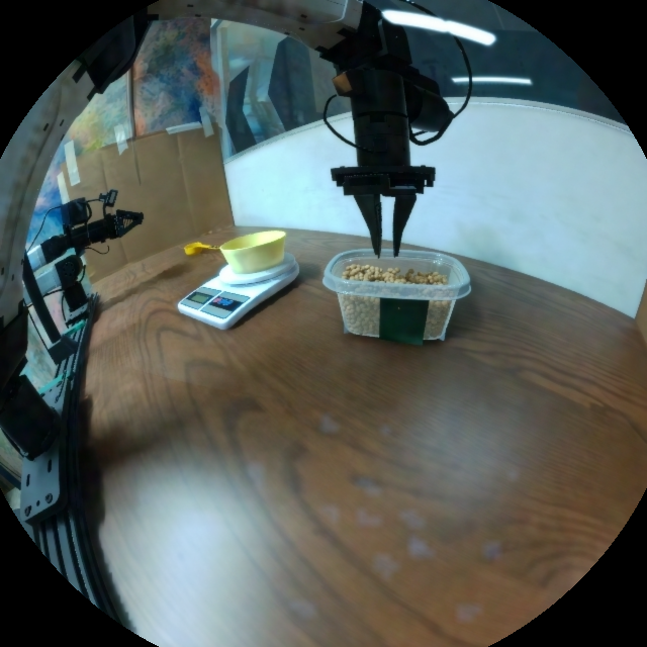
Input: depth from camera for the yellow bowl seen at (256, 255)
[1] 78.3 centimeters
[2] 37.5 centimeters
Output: 2
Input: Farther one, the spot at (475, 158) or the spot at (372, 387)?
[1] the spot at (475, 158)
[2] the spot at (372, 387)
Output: 1
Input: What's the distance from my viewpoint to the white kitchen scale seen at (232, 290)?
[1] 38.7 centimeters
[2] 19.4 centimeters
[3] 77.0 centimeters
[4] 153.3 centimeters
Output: 1
